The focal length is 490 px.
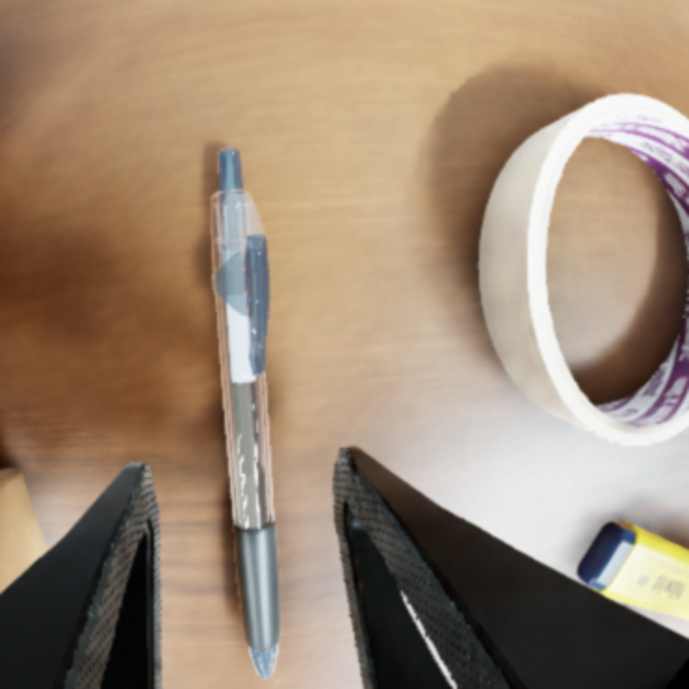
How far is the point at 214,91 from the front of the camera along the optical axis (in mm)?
106

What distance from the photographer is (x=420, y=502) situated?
0.069 m

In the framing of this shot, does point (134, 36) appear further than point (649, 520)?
No

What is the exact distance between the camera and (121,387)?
112mm

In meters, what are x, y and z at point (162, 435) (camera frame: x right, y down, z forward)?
(-0.045, 0.023, 0.115)

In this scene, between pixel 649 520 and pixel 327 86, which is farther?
pixel 649 520

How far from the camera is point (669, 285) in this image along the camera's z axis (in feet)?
0.445

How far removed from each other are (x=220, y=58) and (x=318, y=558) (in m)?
0.135

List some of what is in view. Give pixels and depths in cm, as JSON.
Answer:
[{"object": "yellow highlighter", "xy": [658, 582], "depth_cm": 13.6}, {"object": "pen", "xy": [236, 333], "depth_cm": 10.5}]

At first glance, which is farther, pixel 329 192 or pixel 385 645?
pixel 329 192

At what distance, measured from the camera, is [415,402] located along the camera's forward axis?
4.90 inches

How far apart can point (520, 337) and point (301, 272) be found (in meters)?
0.054

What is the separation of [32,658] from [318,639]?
0.379 feet

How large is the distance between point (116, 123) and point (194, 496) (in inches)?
3.89

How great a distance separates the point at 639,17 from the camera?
125 millimetres

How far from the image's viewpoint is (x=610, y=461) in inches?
5.47

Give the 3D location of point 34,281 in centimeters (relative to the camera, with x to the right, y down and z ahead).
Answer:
(-7.8, -1.5, 10.4)

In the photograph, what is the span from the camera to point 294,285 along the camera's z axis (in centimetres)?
11.6
